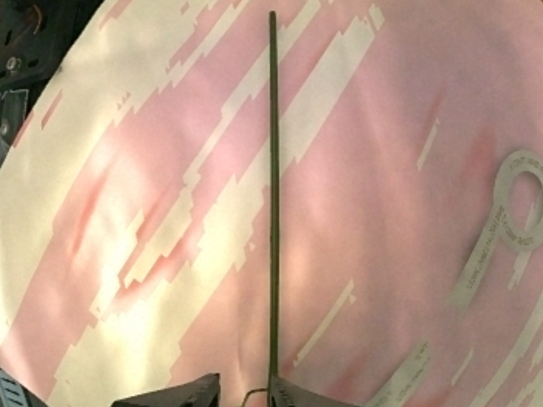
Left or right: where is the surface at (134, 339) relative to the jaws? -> left
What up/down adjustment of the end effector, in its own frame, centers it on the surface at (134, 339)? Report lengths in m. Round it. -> up by 0.01
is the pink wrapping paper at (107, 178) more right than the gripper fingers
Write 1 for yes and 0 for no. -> 0
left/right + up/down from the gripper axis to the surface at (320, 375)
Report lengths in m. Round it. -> right by 0.04, then down by 0.01
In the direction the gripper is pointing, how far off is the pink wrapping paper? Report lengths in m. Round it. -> 0.03
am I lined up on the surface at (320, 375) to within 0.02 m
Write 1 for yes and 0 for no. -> 0
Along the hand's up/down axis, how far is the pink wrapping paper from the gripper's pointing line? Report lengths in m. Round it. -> up by 0.11
